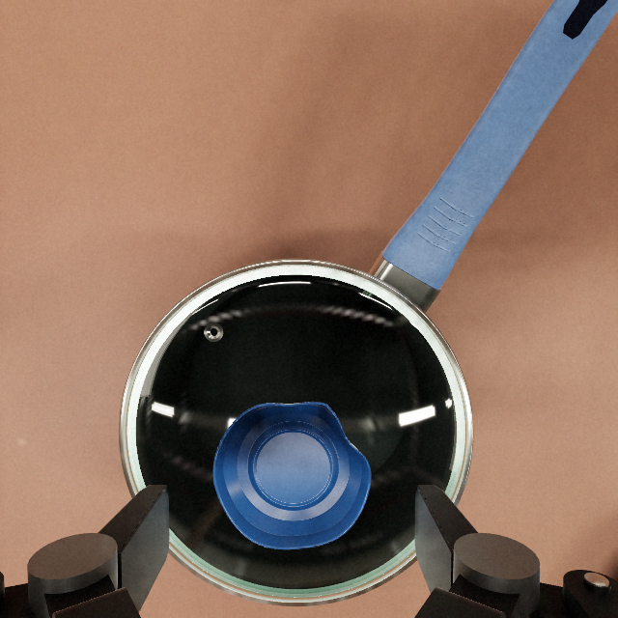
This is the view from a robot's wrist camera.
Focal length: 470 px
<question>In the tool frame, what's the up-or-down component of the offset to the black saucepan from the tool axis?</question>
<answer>Up 5 inches</answer>
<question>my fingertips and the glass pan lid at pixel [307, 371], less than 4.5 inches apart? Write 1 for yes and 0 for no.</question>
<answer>1</answer>
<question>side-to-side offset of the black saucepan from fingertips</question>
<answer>Right 3 inches</answer>
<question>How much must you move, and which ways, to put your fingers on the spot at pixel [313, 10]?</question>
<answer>Right 0 inches / up 10 inches / forward 6 inches</answer>
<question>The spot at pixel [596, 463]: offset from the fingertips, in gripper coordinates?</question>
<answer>Right 8 inches / down 2 inches / forward 6 inches</answer>
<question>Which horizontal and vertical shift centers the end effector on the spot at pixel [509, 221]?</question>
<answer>Right 5 inches / up 4 inches</answer>
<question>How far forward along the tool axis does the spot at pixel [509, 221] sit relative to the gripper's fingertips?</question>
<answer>6 inches</answer>
